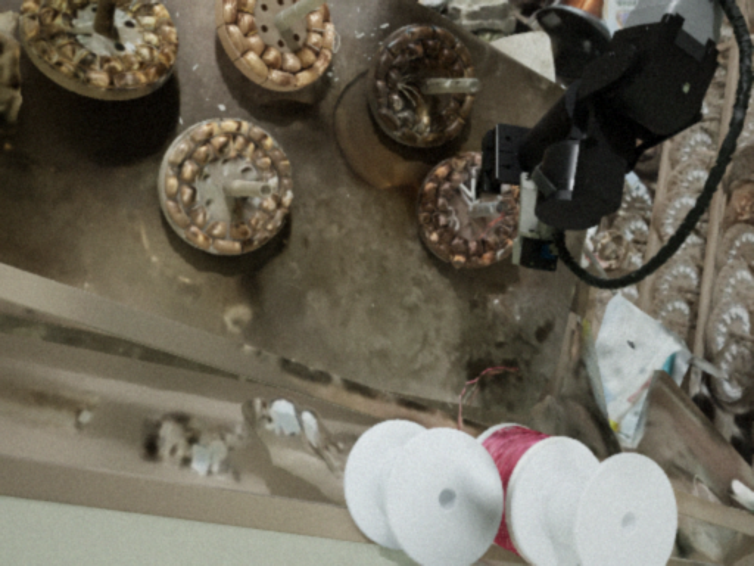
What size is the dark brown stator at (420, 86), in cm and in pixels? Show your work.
Physical size ≈ 14.4 cm
Edge pixels: (394, 139), (448, 31)
Apparent size = √((448 − 394)² + (139 − 31)²) = 121 px
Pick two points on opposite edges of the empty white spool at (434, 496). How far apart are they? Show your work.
Physical size ≈ 16.7 cm
Edge pixels: (344, 481), (503, 508)
Apparent size = √((503 − 344)² + (508 − 481)²) = 161 px
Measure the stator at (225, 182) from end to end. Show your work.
Physical size ≈ 14.2 cm
Edge pixels: (225, 117), (225, 254)
Apparent size = 254 − 117 = 137 px
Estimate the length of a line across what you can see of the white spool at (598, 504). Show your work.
Physical size ≈ 16.3 cm
Edge pixels: (511, 504), (675, 504)
Apparent size = 675 − 511 = 164 px
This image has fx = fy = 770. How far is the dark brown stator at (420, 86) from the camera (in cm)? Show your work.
Distance = focal length × physical size ÷ apparent size = 770 × 14.4 ÷ 121 = 91.6 cm
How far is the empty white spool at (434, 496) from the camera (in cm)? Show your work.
Distance = focal length × physical size ÷ apparent size = 770 × 16.7 ÷ 161 = 79.9 cm
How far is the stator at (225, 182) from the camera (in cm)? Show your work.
Distance = focal length × physical size ÷ apparent size = 770 × 14.2 ÷ 137 = 79.8 cm
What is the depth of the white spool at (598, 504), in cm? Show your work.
Distance = focal length × physical size ÷ apparent size = 770 × 16.3 ÷ 164 = 76.5 cm
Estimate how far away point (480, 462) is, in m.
0.79
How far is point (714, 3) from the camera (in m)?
0.61
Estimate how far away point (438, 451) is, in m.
0.76
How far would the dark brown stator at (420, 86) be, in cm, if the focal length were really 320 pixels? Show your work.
Distance = focal length × physical size ÷ apparent size = 320 × 14.4 ÷ 121 = 38.1 cm
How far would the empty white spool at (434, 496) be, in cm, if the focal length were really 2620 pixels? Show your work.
Distance = focal length × physical size ÷ apparent size = 2620 × 16.7 ÷ 161 = 271.8 cm
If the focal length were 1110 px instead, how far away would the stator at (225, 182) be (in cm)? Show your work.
Distance = focal length × physical size ÷ apparent size = 1110 × 14.2 ÷ 137 = 115.1 cm
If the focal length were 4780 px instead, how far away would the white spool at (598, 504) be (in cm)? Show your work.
Distance = focal length × physical size ÷ apparent size = 4780 × 16.3 ÷ 164 = 475.1 cm
